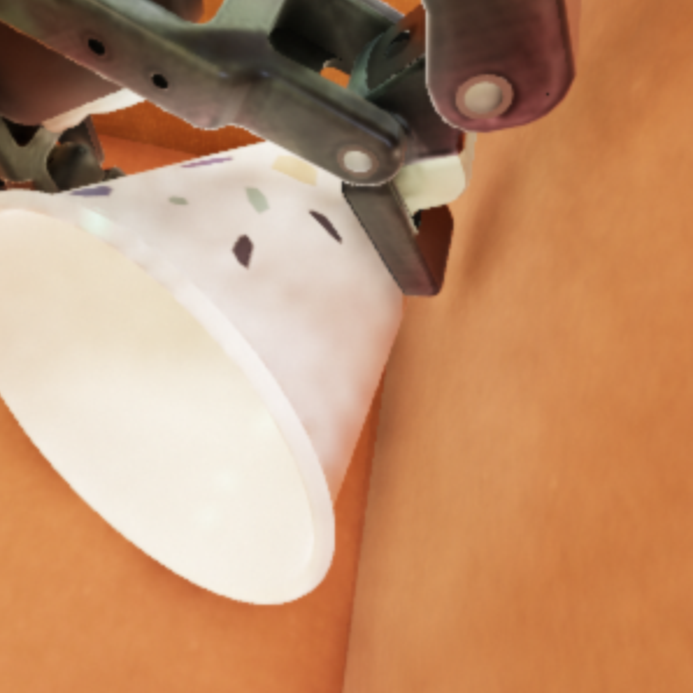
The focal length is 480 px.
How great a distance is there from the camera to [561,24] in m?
0.047

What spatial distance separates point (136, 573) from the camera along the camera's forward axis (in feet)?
0.357

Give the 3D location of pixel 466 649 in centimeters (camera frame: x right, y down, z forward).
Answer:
(1.1, 3.5, 6.9)

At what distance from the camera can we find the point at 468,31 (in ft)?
0.158

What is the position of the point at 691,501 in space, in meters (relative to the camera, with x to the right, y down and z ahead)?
(0.022, 0.010, 0.042)

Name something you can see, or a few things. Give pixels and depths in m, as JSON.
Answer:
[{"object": "white patterned paper cup", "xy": [245, 287], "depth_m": 0.062}]

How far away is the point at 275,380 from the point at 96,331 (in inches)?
3.32

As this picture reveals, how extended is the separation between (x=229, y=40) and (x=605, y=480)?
62mm

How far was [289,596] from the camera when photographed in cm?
8.4

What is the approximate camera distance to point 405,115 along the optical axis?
0.214ft

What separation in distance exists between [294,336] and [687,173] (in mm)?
44

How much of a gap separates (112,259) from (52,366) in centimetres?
3.1

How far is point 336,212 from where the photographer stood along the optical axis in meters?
0.091

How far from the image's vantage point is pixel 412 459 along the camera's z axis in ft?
0.371

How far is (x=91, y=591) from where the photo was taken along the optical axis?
4.07 inches
